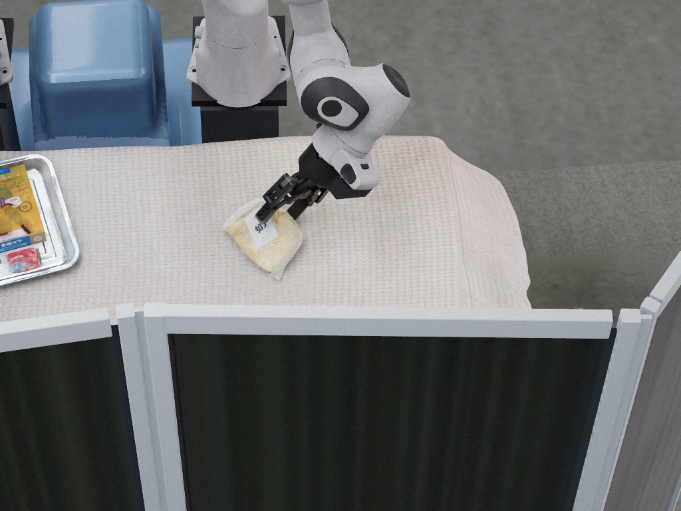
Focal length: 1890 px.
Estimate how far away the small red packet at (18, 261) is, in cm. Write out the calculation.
Physical size ≈ 5.8 cm
Opposite edges: (6, 265), (40, 256)
Size in the image = √((40 - 6)² + (265 - 256)²) = 35 px
Distance = focal length × physical size / size in the image = 1890 × 5.8 / 35 = 313.2 cm
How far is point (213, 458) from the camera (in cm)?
218.4
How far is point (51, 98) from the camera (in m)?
3.410
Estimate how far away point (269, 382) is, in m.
2.044
